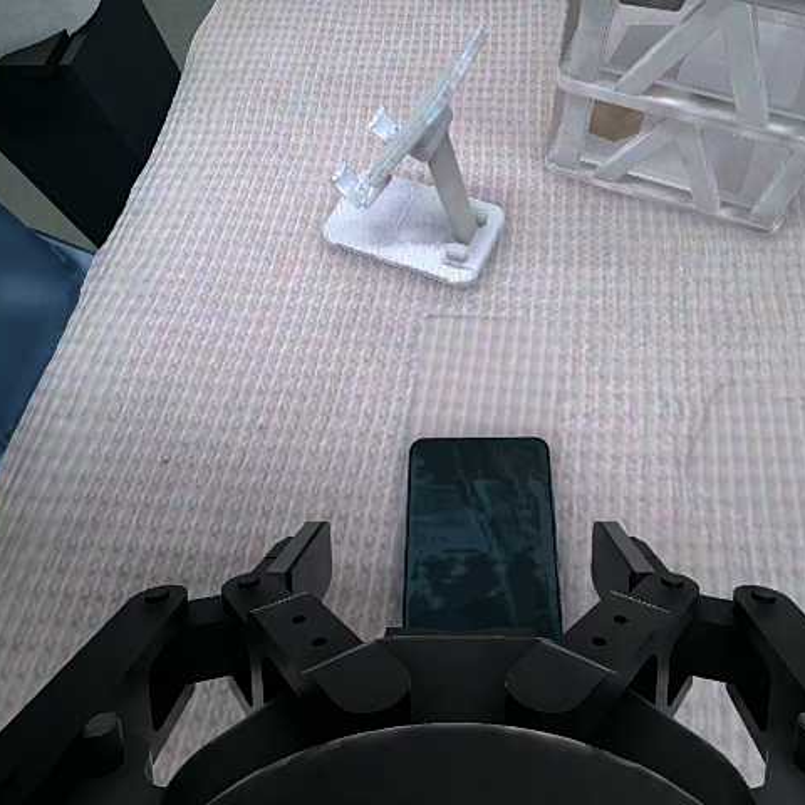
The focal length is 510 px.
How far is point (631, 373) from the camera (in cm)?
29.2
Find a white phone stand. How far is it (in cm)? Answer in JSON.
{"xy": [384, 230], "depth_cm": 32.9}
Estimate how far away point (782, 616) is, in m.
0.11
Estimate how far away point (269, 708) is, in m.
0.08
